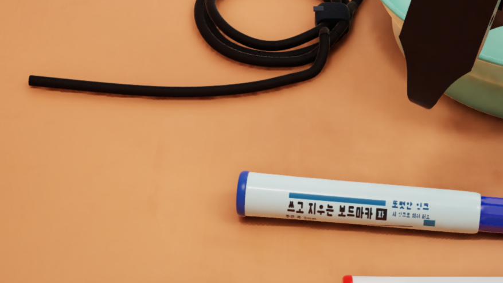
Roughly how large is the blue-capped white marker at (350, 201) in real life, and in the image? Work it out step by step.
Real span: about 9.7 cm
Edges: (236, 193), (480, 211)
Span in pixels = sqrt((480 - 236)^2 + (211 - 193)^2) = 245 px
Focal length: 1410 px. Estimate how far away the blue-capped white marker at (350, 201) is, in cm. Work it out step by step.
Distance = focal length * real span / span in pixels = 1410 * 9.7 / 245 = 55.8 cm
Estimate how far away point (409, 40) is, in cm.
52.1
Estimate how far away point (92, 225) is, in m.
0.573
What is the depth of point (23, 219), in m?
0.575
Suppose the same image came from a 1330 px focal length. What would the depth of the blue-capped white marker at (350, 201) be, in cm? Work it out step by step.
Distance = focal length * real span / span in pixels = 1330 * 9.7 / 245 = 52.7 cm
